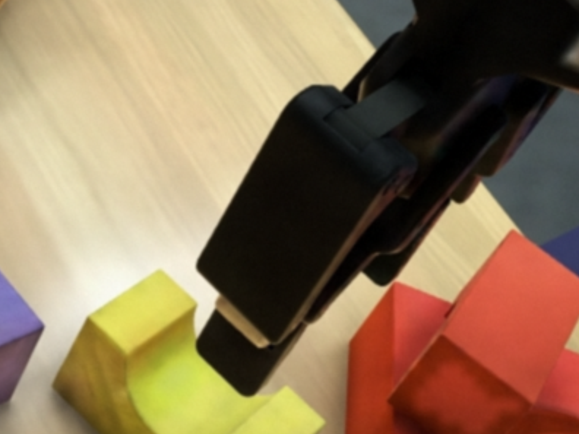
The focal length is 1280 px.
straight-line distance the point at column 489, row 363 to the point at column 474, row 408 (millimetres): 17
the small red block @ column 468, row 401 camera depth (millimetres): 410
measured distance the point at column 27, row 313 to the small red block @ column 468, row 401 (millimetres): 142
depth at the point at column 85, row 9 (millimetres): 570
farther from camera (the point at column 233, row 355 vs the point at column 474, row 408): point at column 474, row 408
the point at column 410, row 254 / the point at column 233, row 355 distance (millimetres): 77
